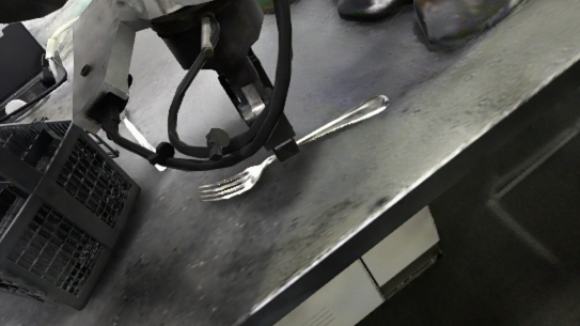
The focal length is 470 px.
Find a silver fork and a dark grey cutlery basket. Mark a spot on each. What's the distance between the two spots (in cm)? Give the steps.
Silver fork: pixel (371, 104), depth ≈ 44.5 cm
Dark grey cutlery basket: pixel (48, 191), depth ≈ 41.2 cm
Difference across the image ≈ 30.4 cm
Depth difference = 44.5 - 41.2 = 3.3 cm
Straight-line distance = √(difference across the image² + depth difference²) = √(30.4² + 3.3²) = 30.6 cm
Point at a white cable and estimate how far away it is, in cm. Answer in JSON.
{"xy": [50, 53], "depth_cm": 84.7}
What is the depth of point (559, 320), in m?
1.079
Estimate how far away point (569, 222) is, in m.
1.193
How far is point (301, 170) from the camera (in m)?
0.439
